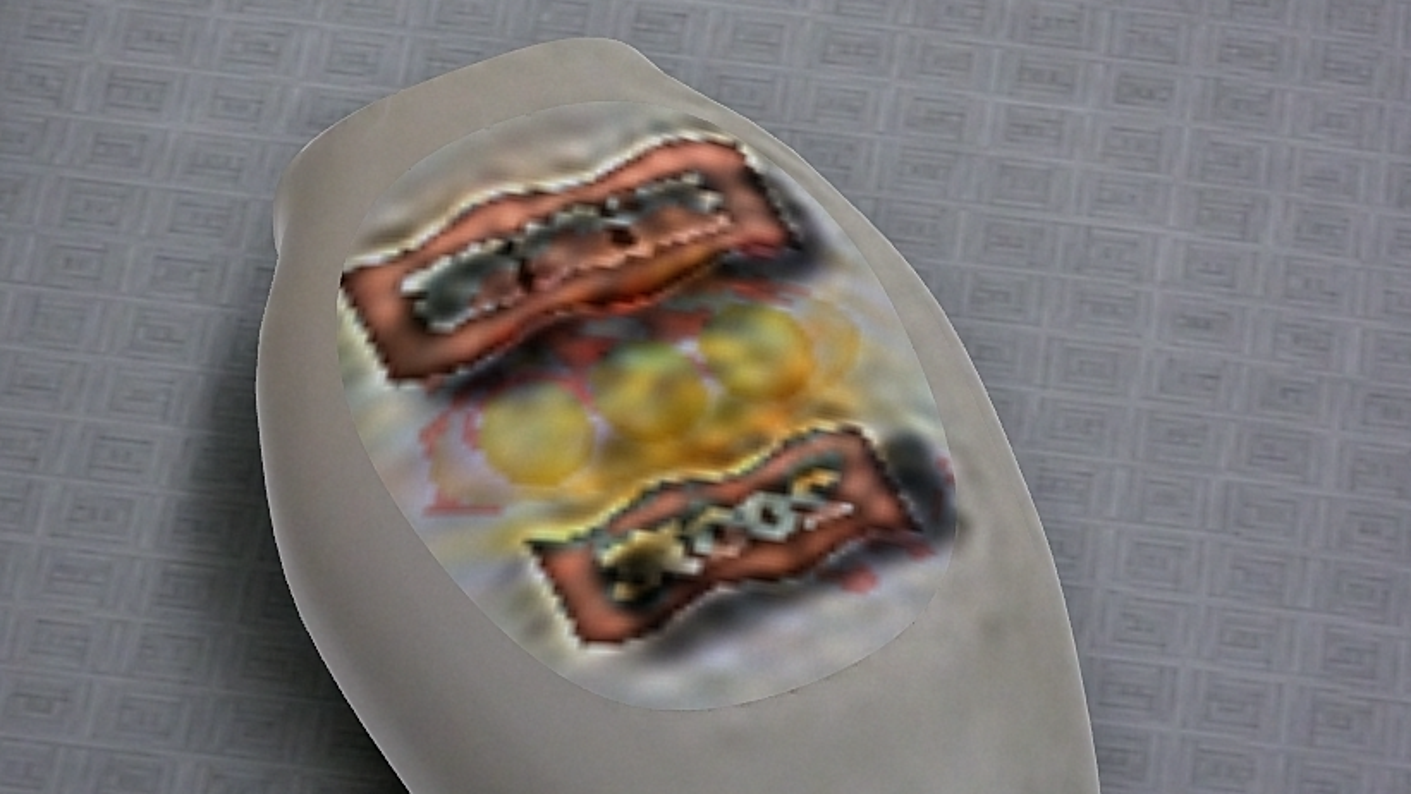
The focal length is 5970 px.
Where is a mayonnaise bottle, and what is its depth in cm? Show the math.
Pixel: (612, 514)
Edge pixels: (257, 415), (998, 415)
Apparent size = 998 − 257 = 741 px
True size ≈ 7.7 cm
Distance from the camera = focal length × true size ÷ apparent size = 5970 × 7.7 ÷ 741 = 62.0 cm
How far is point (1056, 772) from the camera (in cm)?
59.3
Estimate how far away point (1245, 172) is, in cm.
68.4
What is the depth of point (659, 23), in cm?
69.3
